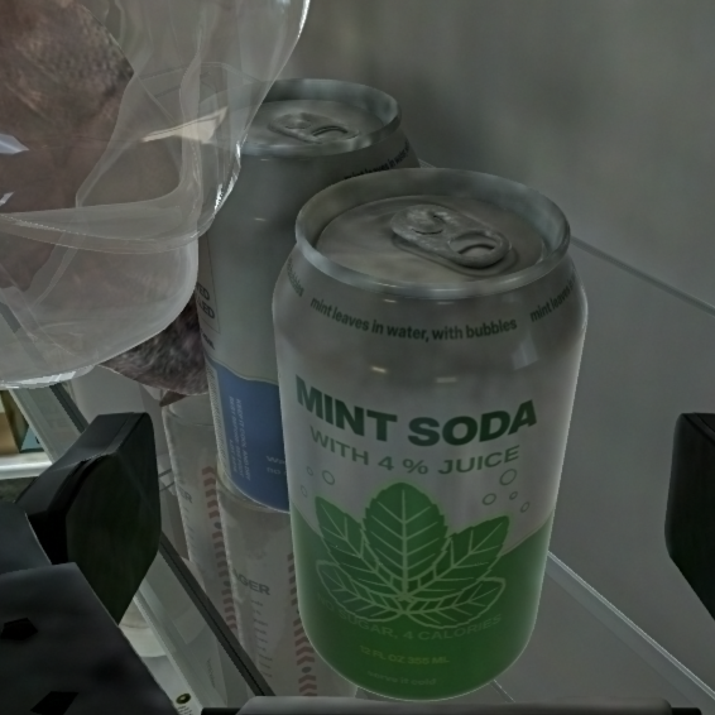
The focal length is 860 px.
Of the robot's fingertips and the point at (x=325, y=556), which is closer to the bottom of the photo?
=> The point at (x=325, y=556) is closer to the bottom edge than the robot's fingertips.
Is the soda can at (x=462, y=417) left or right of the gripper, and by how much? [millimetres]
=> That's 11 mm right.
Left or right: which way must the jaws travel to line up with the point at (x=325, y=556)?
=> Should be left.
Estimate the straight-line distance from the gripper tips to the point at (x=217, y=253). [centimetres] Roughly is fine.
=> About 11 cm from the point at (x=217, y=253).
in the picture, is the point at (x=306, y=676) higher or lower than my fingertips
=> In the picture, the point at (x=306, y=676) appears lower than the fingertips.
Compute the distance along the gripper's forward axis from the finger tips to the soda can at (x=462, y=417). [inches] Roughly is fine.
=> 1 in forward.
